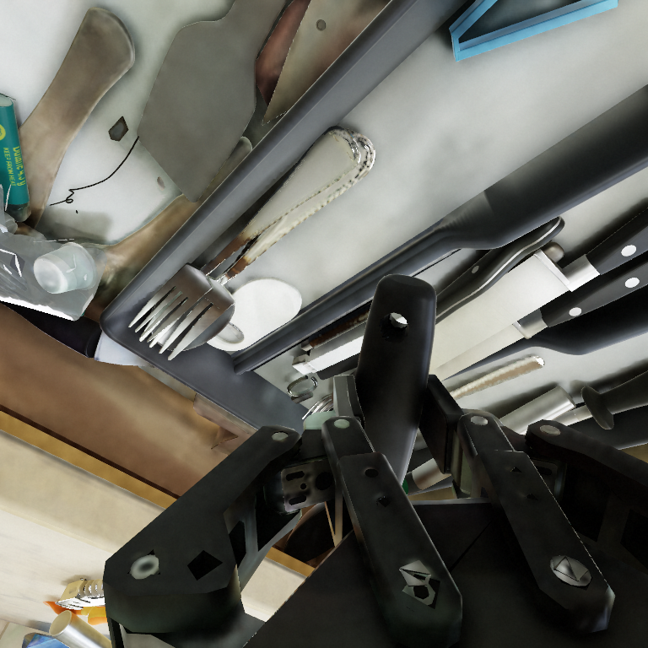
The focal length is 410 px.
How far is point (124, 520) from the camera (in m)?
0.209
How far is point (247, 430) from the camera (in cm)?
40.4
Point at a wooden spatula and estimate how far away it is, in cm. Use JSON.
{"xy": [41, 155], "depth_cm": 26.6}
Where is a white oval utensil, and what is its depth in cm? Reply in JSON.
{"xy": [278, 298], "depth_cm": 31.4}
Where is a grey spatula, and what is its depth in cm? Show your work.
Location: (203, 75)
Endpoints: (159, 69), (255, 107)
Apparent size = √((255 − 159)² + (107 − 69)²) = 103 px
Actual size ≈ 5.5 cm
Depth = focal length × actual size / apparent size = 410 × 5.5 / 103 = 21.9 cm
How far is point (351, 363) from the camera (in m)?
0.357
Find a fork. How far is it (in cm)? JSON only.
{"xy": [325, 153], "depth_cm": 22.7}
